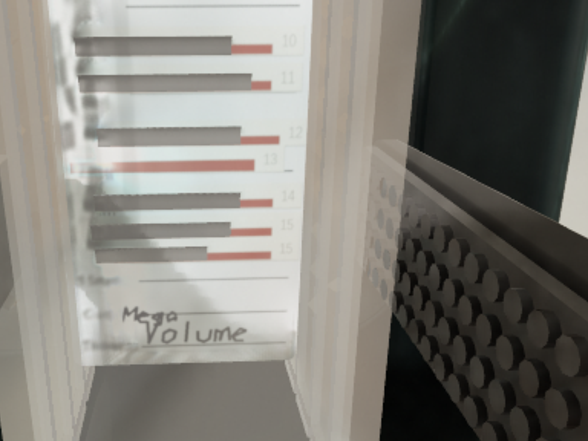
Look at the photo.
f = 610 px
I'd like the distance from the camera to the clear acrylic holder seen at (103, 80). [cm]

7.1 cm

Which sits in front relative to the camera, the point at (426, 294) or the point at (539, 326)?

The point at (539, 326)

So how far away from us is the point at (470, 414) in this picture? [cm]

6.6 cm

Distance of the point at (564, 22) from the lens? [cm]

12.8 cm

